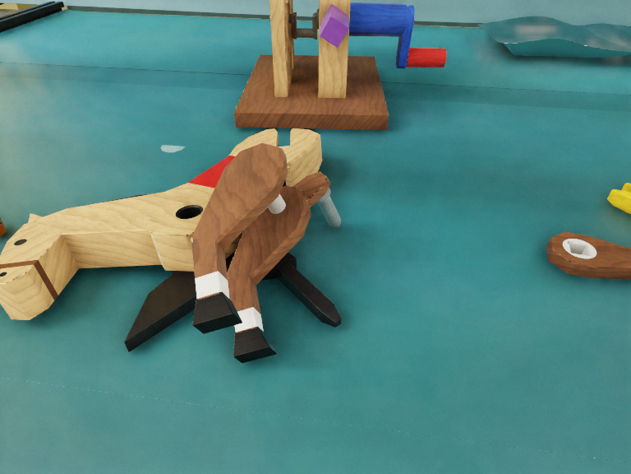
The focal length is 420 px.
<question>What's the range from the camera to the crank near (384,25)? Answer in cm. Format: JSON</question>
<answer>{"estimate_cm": 33.0}</answer>
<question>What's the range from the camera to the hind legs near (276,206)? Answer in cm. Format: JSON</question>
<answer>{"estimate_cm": 19.2}</answer>
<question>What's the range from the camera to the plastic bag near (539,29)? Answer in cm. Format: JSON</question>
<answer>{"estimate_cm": 48.1}</answer>
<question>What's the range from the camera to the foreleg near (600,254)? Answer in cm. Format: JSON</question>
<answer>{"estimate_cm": 20.2}</answer>
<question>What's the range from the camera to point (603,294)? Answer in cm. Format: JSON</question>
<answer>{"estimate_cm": 19.2}</answer>
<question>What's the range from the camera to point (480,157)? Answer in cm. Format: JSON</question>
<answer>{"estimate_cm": 29.1}</answer>
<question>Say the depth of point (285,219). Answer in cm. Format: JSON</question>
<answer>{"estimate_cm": 19.1}</answer>
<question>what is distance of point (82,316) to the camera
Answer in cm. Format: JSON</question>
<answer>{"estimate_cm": 18.1}</answer>
